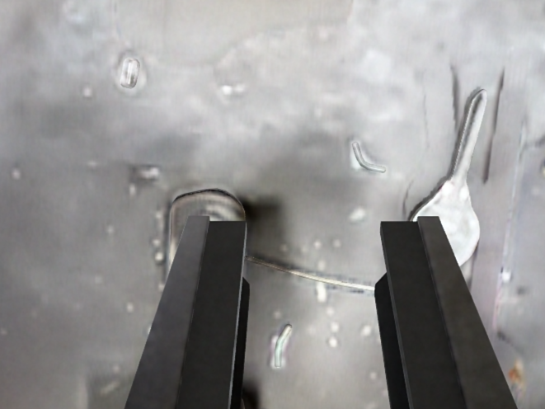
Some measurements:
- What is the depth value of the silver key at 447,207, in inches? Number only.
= 8
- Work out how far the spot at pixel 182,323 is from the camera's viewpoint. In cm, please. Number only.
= 11
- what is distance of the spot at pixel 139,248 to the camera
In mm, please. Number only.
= 193
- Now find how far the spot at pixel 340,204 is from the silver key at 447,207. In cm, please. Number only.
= 3
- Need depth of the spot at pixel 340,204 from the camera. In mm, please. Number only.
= 194
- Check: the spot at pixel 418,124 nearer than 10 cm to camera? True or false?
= False
